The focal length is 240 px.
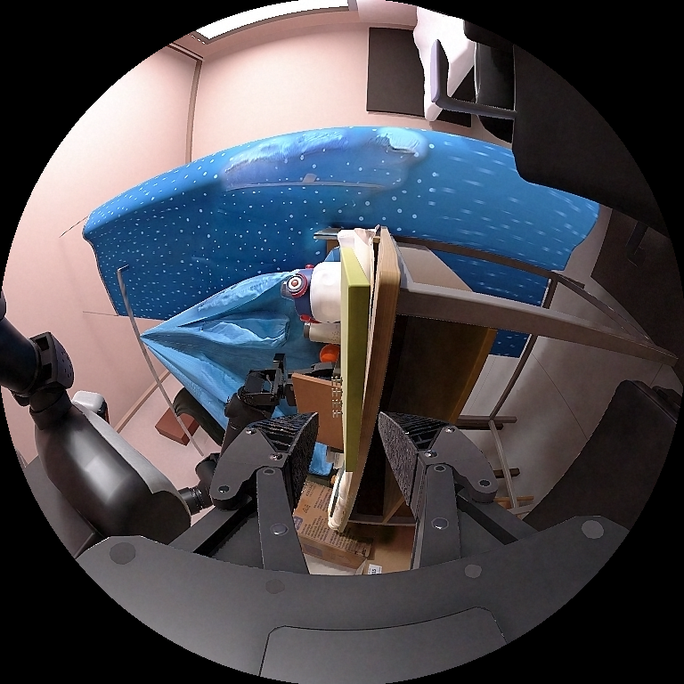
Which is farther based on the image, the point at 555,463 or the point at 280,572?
the point at 555,463

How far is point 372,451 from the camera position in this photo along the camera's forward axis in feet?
2.447

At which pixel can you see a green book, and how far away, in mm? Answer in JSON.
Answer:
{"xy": [356, 293], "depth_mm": 125}

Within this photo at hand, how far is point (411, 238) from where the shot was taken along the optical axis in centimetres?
54.8

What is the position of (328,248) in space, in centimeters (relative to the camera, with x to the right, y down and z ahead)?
(-3.9, -26.5, 63.4)

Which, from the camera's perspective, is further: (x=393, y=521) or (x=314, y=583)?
(x=393, y=521)

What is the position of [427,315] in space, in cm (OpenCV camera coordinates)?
(7.5, -2.3, 19.8)

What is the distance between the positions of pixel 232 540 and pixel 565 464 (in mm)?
954

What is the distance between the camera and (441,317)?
197 millimetres

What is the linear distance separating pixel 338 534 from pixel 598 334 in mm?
782

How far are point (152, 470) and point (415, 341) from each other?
0.587 meters

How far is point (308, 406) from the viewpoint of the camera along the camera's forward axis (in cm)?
48.5

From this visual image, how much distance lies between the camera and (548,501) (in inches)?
11.41

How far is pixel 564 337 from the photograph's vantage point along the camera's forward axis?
18.0 centimetres

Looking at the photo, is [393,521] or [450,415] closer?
[450,415]

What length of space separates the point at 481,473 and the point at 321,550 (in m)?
0.879

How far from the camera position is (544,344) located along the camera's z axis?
71.7 cm

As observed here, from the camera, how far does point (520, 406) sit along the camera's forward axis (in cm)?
82.8
